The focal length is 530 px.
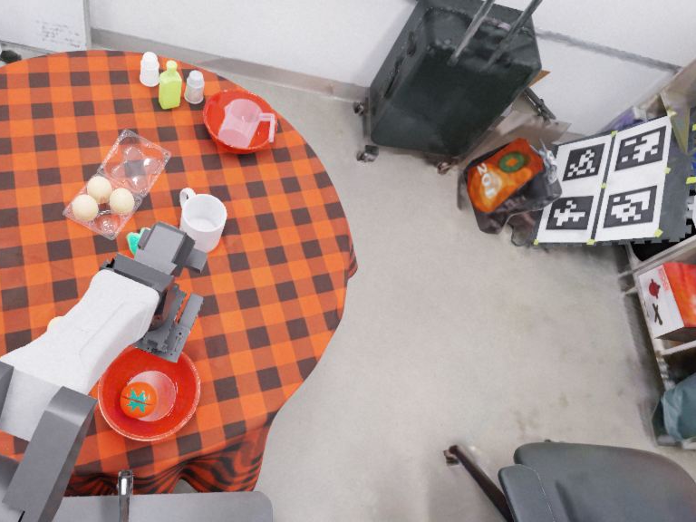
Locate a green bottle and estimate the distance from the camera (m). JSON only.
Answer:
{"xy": [173, 92], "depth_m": 1.123}

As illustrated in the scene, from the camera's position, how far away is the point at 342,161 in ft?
7.288

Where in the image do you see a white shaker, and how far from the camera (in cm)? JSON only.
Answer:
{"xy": [148, 80], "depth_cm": 115.2}

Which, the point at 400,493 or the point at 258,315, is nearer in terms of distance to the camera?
the point at 258,315

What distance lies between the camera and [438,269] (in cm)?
215.4

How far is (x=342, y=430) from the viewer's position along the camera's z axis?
1744 millimetres

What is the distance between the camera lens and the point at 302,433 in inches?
66.74

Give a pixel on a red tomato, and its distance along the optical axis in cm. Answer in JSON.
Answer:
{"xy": [134, 407], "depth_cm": 84.6}

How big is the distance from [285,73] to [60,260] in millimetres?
1528

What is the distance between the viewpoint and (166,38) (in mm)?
2034

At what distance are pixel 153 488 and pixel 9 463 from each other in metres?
0.644

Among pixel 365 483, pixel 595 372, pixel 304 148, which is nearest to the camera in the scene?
pixel 304 148

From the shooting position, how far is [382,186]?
2.240m

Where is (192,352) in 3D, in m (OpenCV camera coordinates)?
(-0.285, 0.169, 0.957)

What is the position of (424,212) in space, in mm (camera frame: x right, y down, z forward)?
(317, -203, 2256)

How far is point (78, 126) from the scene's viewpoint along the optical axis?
1067mm

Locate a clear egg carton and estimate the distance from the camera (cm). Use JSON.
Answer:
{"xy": [140, 167], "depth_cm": 106.1}

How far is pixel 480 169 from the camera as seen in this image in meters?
2.337

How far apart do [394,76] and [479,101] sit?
1.107 ft

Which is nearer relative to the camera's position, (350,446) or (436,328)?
(350,446)

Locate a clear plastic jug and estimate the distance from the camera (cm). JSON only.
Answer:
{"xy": [235, 129], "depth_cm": 110.9}

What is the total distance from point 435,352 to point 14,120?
1.518 m
